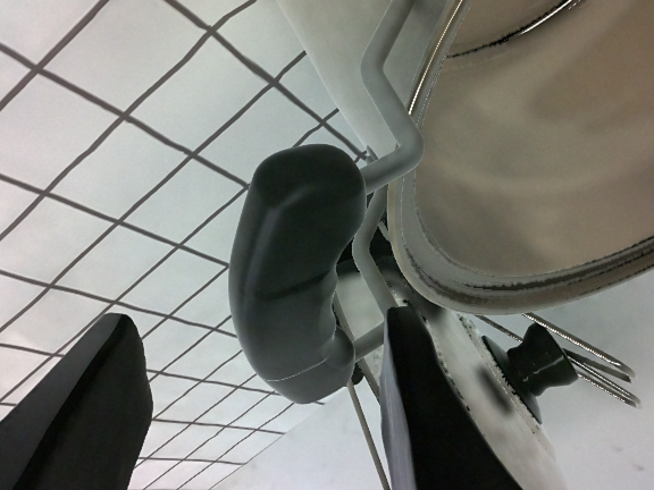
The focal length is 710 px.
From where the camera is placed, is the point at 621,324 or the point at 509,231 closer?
the point at 509,231

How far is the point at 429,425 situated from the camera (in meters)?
0.100

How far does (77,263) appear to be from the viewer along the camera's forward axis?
329mm

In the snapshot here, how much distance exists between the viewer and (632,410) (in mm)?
463

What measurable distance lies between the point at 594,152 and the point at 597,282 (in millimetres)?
61

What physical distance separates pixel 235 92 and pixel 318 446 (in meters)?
0.387

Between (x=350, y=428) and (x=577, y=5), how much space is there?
14.97 inches

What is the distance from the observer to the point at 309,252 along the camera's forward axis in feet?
0.378

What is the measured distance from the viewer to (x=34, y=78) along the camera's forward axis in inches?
9.62

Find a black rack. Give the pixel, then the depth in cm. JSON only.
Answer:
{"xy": [603, 355], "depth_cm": 29.9}

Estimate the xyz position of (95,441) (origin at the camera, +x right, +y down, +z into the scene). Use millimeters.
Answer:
(-37, 31, 113)

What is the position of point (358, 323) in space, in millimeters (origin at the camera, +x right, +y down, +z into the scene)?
(14, 36, 319)

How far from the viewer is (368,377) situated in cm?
30.0

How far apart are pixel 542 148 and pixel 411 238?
0.446 ft

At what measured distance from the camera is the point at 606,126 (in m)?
0.300

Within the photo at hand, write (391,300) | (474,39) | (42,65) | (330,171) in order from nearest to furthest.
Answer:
(330,171) → (391,300) → (42,65) → (474,39)

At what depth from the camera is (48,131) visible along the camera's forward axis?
10.41 inches

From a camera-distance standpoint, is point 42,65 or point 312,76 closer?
point 42,65
